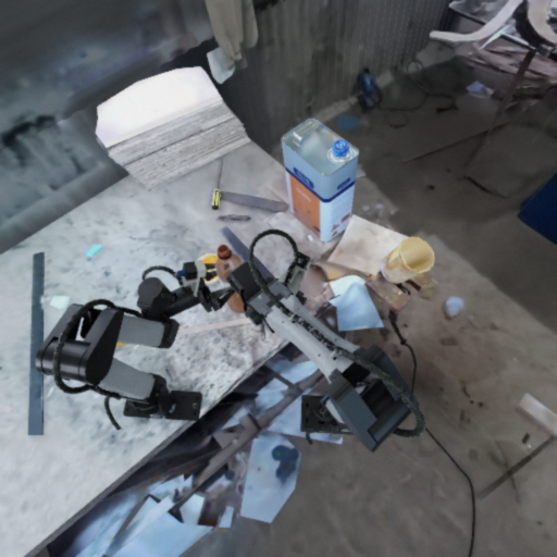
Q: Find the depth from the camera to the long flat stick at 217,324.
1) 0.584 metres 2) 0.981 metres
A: 2) 0.981 metres
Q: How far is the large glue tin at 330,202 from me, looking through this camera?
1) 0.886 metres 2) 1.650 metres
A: 1) 0.886 metres
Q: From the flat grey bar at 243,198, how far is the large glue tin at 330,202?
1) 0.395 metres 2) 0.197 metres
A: 1) 0.395 metres
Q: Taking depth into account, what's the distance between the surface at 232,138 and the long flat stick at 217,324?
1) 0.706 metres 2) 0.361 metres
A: 1) 0.706 metres
